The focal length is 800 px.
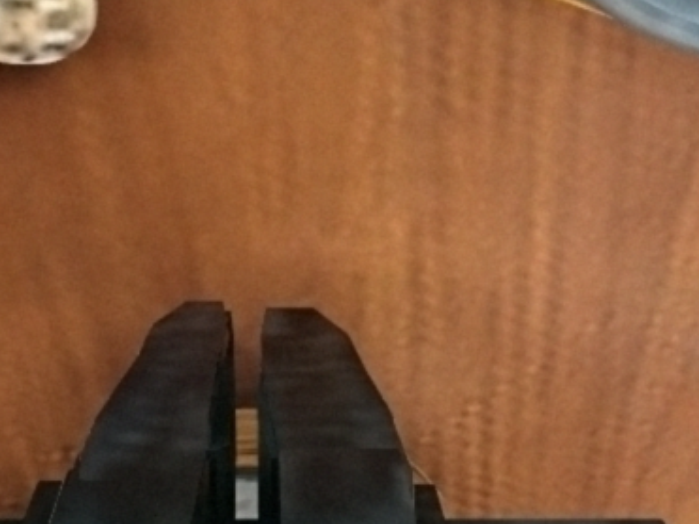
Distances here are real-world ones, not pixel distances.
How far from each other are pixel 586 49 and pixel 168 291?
0.270ft

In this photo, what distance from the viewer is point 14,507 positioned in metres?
0.162

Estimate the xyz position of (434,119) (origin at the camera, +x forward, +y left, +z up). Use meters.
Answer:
(0.137, -0.014, 0.024)

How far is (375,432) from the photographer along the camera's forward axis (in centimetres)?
9.3

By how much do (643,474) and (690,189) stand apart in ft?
0.207

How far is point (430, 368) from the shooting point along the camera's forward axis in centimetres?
15.7

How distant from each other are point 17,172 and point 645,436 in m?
0.133

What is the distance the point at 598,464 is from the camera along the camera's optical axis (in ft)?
0.562

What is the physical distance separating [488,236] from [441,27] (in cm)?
3.8

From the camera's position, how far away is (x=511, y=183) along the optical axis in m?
0.143

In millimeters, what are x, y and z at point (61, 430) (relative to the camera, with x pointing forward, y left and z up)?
(155, 58, -34)

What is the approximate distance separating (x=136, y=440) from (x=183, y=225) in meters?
0.058

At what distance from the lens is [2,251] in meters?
0.138

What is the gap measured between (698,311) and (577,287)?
0.024 m

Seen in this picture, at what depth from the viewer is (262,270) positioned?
14.5 cm

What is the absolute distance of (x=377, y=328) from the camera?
0.500 feet

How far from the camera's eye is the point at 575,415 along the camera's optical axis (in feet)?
0.542

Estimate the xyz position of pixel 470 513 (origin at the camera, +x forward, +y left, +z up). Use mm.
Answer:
(174, -26, -54)
